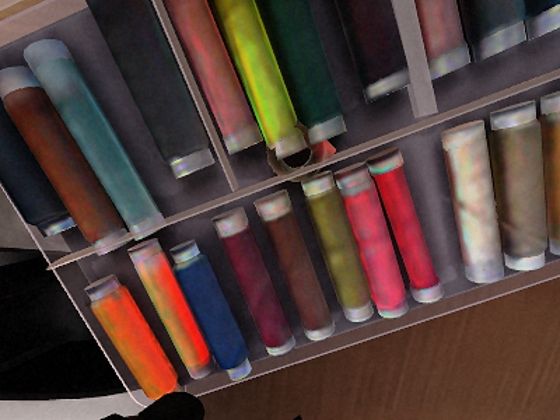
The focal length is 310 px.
Operator: What's the end-to-end length of the blue spool @ (x=214, y=324), in centimetres? Leave out the unit.
Robot: 6.3
Operator: will need to grip the teal spool @ (x=129, y=191), how wide is it
(in centimetres) Leave out the unit.
Robot: 1.3
Operator: I'm curious how wide the blue spool @ (x=214, y=324) is. (in centimetres) Leave out the unit.
Robot: 1.5
Operator: Which is at less depth: the dark green spool @ (x=284, y=23) or the red spool @ (x=413, y=261)?
Robot: dark green spool
